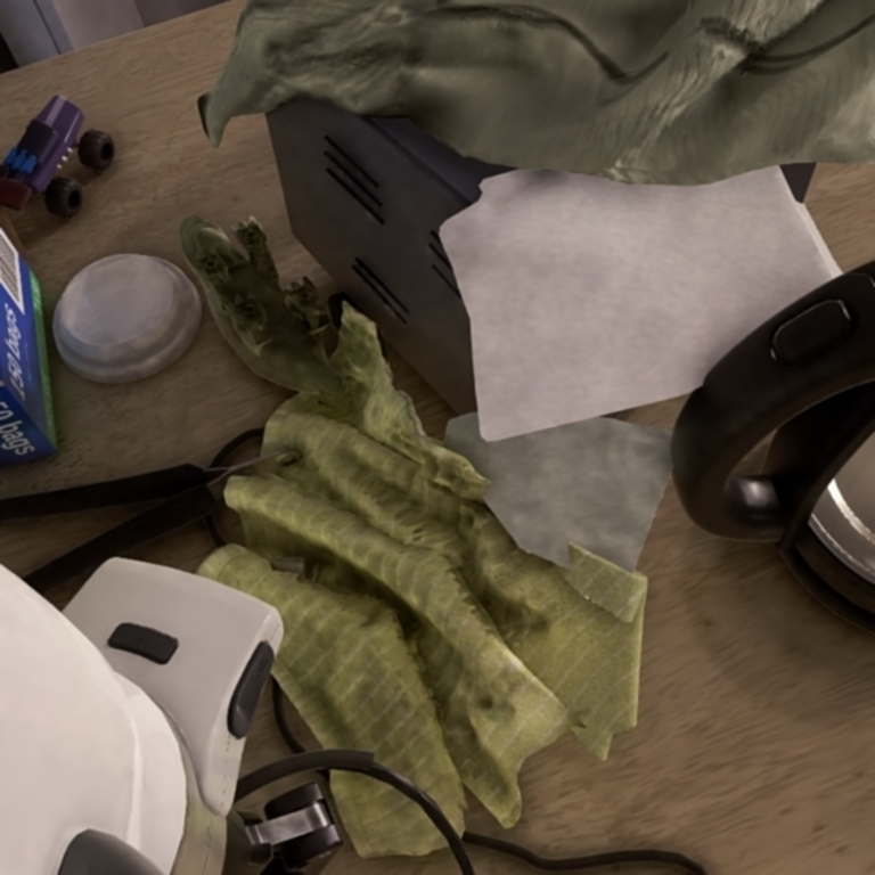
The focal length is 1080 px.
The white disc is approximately nine centimetres in width.
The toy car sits seventy-one centimetres from the camera.
